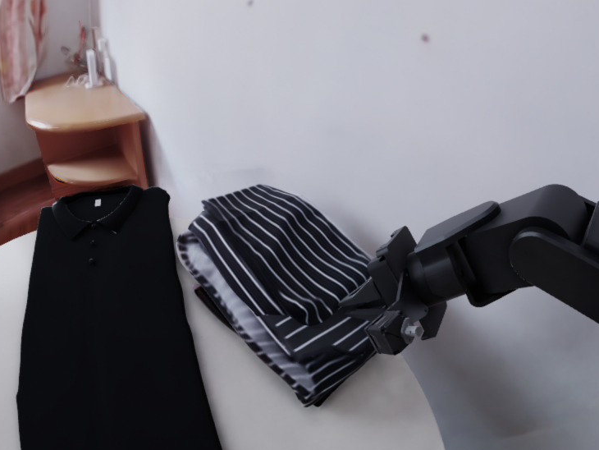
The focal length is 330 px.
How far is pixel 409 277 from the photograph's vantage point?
28.5cm

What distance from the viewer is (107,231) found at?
480 millimetres

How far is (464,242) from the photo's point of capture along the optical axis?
0.253m

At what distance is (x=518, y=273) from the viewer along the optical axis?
0.204 meters

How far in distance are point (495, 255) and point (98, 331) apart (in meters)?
0.435

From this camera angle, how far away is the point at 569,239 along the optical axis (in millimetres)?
169

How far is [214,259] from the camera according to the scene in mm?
396

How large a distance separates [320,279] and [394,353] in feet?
0.543

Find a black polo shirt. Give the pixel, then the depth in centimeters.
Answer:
[125,438], 26.2 centimeters

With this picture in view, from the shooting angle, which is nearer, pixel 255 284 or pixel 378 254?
pixel 378 254

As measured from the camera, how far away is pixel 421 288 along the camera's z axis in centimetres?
28.0

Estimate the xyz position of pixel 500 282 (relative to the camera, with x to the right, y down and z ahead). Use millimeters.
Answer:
(165, 48, 234)

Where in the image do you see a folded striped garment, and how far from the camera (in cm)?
[271,248], 40.7 cm

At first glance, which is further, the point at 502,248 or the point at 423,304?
the point at 423,304

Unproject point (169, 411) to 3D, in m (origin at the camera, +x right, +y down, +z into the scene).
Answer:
(-0.136, 0.203, 0.298)

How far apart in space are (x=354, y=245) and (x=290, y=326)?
0.145 metres

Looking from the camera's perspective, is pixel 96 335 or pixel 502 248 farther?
pixel 96 335

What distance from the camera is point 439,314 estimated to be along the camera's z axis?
0.308m

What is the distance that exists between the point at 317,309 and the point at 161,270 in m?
0.235
